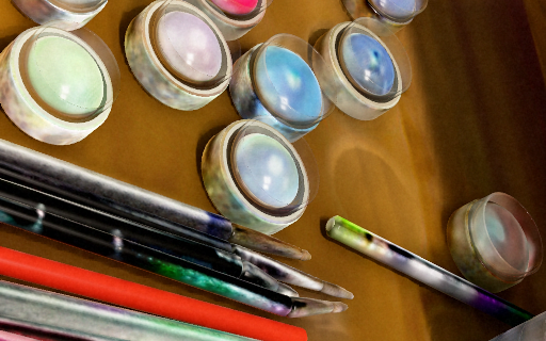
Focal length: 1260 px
(1) Let me know the depth of the point at column 303, row 305. Report lengths in inches. Just the number.
Solution: 16.2
(2) How far from the camera would you say the pearly pale blue pot at column 274, row 156 is? Report lengths in inches. Just the number.
Solution: 16.6
(3) Along the viewing direction, how far away is the pale green pot at column 54, row 66? Report lengths in inches. Just the number.
Solution: 14.8
(4) Depth estimate for the point at column 397, row 253, please. Report lengths in inches. Just the number.
Solution: 18.1
(5) What's the distance from my viewpoint to the point at column 195, row 297? Report lengths in inches. Just the number.
Solution: 15.6
(6) Which is the more distant of the point at column 175, row 338 and the point at column 378, row 297?
Solution: point at column 378, row 297
